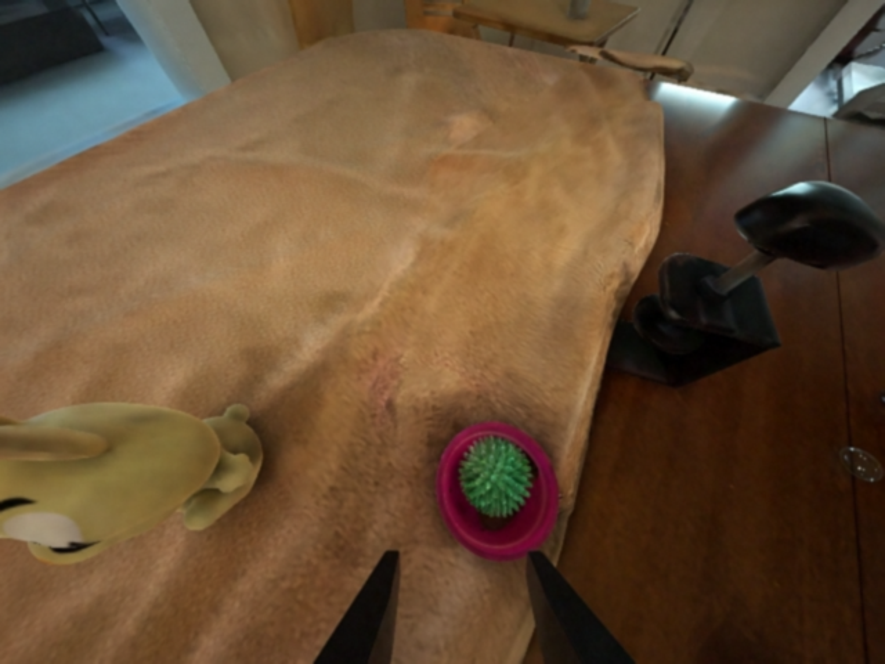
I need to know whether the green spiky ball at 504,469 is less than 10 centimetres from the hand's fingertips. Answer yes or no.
Yes
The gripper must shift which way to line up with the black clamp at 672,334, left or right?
Right
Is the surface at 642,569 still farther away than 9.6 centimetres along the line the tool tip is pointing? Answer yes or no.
No
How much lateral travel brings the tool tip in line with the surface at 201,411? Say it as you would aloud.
Left by seventeen centimetres
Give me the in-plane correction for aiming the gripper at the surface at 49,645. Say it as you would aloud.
Left by nineteen centimetres, down by nine centimetres
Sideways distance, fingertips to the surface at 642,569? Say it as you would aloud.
Right by ten centimetres
